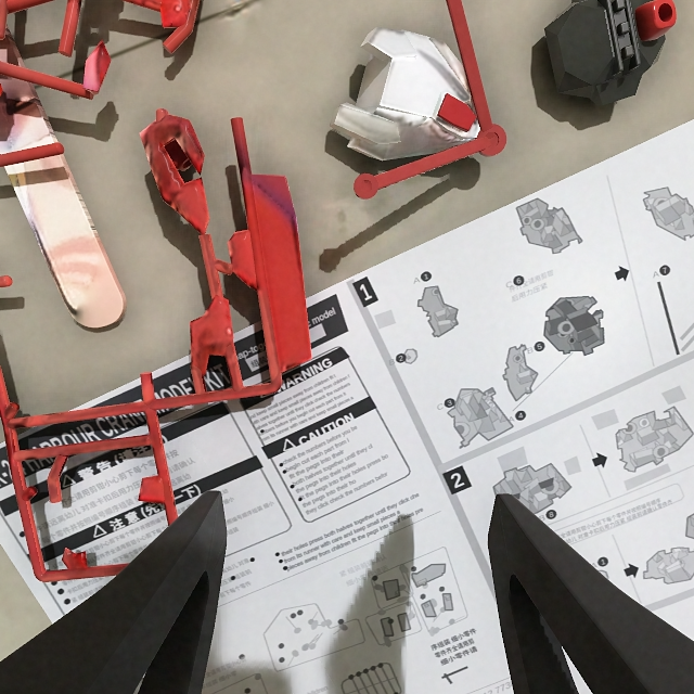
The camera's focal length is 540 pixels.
**Question:** Can you tell me whether point (80, 594) or the red parts runner @ (265, 241) is closer to the camera?
**Answer:** red parts runner @ (265, 241)

**Question:** For this image, determine the depth of the nail file @ (61, 231). Use cm. Leave out the unit.
**Answer:** 13.7

**Question:** Given 20 cm, is the black torso assembly @ (616, 49) nearer the camera than that?
**Answer:** yep

**Question:** What depth would a depth sensor at the camera report for point (492, 628) in cm? Leave out the unit.
**Answer:** 16.4

